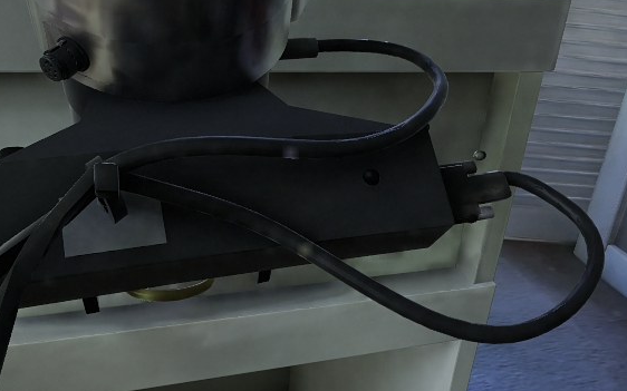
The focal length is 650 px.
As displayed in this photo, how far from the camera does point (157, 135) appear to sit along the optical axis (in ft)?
0.629

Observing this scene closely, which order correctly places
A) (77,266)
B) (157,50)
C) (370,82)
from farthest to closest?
(370,82)
(157,50)
(77,266)

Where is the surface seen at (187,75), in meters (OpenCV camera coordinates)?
(-0.038, -0.037, 0.199)

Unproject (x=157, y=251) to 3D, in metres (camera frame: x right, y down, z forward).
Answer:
(-0.042, 0.015, 0.174)

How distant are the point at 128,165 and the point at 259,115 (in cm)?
5.8

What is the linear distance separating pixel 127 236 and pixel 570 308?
0.413 feet

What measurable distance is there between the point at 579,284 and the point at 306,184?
0.285 ft

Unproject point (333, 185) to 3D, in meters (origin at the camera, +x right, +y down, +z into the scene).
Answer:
(0.006, -0.003, 0.193)

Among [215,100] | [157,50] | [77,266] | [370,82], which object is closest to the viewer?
[77,266]

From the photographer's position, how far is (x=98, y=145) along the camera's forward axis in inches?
7.29

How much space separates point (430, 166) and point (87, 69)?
110 mm

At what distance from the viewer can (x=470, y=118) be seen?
41.1 cm

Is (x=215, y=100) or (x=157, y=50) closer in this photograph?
(x=157, y=50)

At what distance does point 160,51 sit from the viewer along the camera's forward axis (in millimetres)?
191

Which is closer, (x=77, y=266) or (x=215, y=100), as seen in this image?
(x=77, y=266)

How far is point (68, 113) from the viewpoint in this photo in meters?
0.331

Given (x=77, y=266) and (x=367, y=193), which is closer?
(x=77, y=266)

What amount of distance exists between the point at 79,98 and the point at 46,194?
61 millimetres

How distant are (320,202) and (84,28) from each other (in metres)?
0.084

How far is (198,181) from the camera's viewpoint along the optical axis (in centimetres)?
18.3

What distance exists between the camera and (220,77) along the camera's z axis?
8.07 inches

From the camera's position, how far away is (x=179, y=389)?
2.758 ft

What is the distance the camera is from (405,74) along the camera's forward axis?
1.257 ft
